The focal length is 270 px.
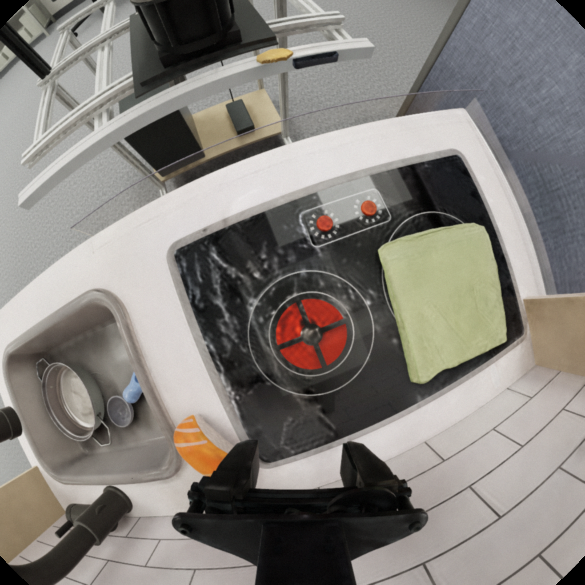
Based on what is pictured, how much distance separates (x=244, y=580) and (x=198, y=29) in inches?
17.08

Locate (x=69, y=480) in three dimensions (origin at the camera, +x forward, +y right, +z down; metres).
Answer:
(0.181, -0.256, 0.216)

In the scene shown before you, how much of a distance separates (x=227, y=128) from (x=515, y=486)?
3.317ft

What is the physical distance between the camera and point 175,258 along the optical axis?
0.631ft

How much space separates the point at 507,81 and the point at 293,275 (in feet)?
1.14

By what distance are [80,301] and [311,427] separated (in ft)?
0.73

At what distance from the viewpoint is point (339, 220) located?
0.635ft

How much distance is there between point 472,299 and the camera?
0.18 metres

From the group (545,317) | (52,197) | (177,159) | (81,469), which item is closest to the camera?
(545,317)

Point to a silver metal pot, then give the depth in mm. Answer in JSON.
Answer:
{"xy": [62, 400], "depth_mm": 251}

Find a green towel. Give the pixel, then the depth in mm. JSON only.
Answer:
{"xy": [425, 287], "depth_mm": 184}

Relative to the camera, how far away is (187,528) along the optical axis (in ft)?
0.23

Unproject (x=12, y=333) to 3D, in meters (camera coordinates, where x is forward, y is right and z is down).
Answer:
(0.193, -0.328, 0.049)

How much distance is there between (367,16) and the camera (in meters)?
0.90

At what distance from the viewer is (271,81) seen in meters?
0.87

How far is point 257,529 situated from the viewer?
72 mm

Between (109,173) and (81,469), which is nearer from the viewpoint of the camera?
(81,469)

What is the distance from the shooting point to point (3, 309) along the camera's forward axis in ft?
0.64

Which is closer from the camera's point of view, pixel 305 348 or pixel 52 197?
pixel 305 348
